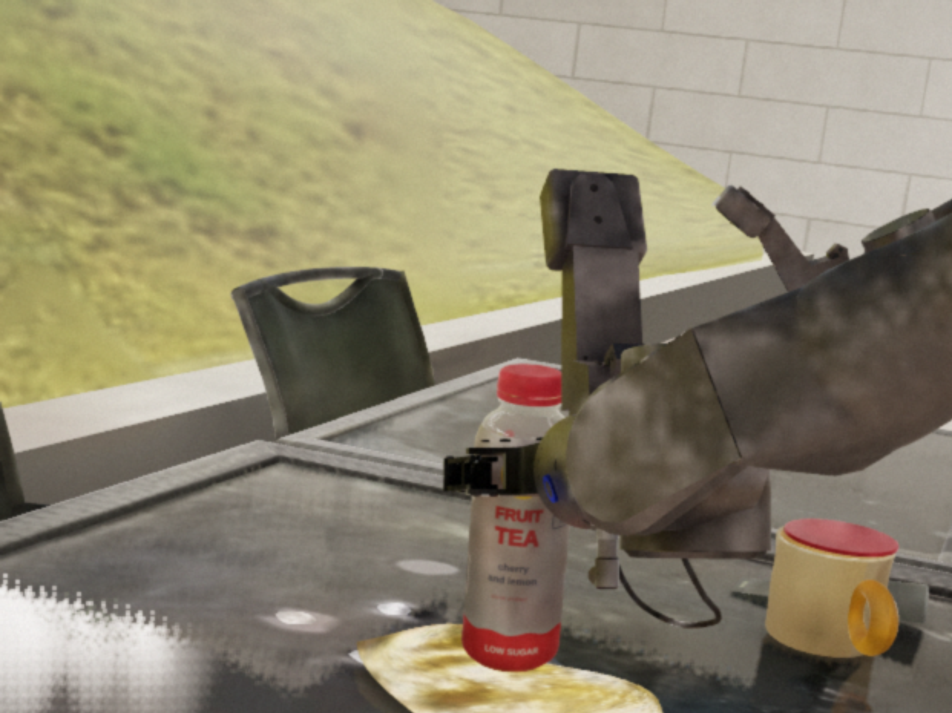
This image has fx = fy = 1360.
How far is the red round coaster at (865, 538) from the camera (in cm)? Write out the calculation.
Actual size ~ 8.9 cm
Opposite edges: (783, 528), (898, 547)
Apparent size = sqrt((898 - 783)**2 + (547 - 528)**2) = 117 px
Distance from the camera = focal length * actual size / apparent size = 1360 * 8.9 / 117 = 103.5 cm
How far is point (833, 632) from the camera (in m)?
1.03
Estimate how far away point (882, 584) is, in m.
1.00
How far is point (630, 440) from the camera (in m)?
0.49
